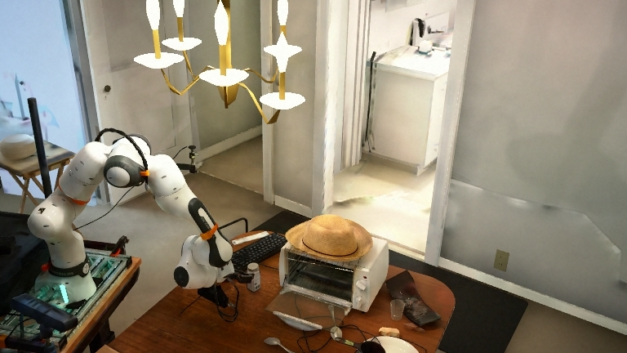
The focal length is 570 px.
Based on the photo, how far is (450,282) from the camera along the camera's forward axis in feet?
11.80

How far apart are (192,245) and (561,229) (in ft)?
7.32

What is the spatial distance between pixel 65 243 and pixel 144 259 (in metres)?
1.97

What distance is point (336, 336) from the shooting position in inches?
78.34

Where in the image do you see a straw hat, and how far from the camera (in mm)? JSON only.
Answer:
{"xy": [315, 239], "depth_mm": 2056}

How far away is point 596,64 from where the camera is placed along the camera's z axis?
2809 millimetres

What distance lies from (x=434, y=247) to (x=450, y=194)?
39.9cm

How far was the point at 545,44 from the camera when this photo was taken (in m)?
2.91

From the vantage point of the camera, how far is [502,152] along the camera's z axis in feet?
10.67

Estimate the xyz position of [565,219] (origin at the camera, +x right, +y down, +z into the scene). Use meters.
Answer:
(1.407, 0.239, 3.174)

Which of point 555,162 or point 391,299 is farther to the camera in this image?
point 555,162

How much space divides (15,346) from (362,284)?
3.662ft

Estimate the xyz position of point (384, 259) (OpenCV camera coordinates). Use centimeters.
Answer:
(27.0, 31.7, 217.1)

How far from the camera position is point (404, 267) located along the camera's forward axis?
12.244 ft

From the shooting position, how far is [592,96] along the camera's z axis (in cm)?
287.2

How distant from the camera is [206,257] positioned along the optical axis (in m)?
1.87

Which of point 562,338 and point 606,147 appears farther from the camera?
point 562,338

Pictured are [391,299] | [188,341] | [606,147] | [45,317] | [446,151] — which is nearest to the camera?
[45,317]
